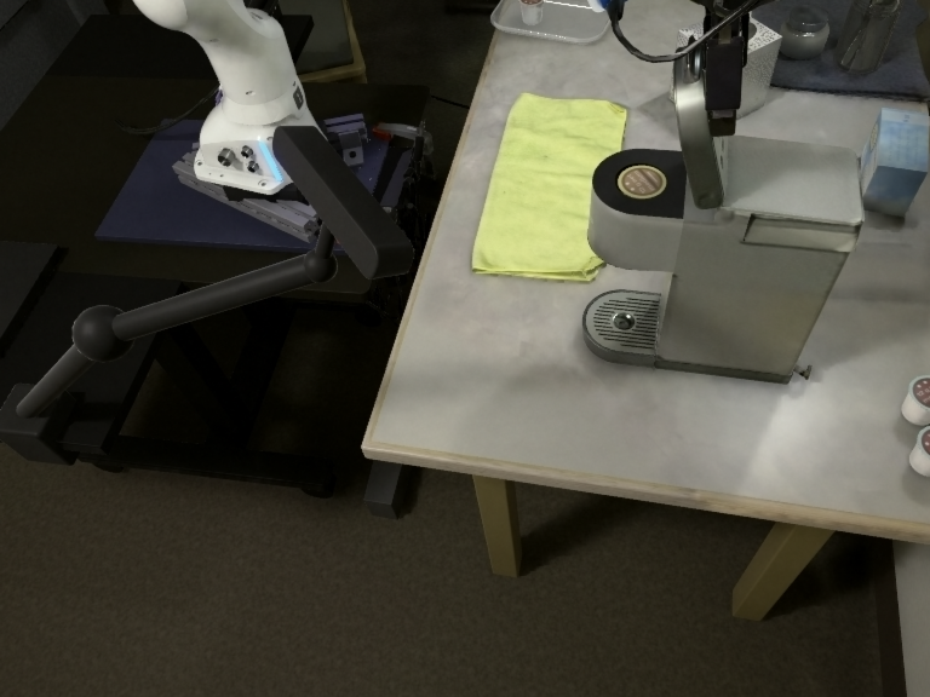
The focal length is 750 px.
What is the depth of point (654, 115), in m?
1.269
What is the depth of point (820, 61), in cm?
129.6
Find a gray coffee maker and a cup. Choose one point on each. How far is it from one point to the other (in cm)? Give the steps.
Gray coffee maker: pixel (756, 259), depth: about 77.8 cm
Cup: pixel (633, 178), depth: about 79.3 cm
Difference across the image: about 15.2 cm
Depth difference = 79.3 - 77.8 = 1.5 cm
Distance = sqrt(difference across the image^2 + depth difference^2) = sqrt(15.2^2 + 1.5^2) = 15.3 cm
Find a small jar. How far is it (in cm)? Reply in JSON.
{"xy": [809, 49], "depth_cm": 128.2}
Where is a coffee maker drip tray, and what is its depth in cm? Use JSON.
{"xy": [615, 312], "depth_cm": 100.4}
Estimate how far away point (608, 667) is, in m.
1.481
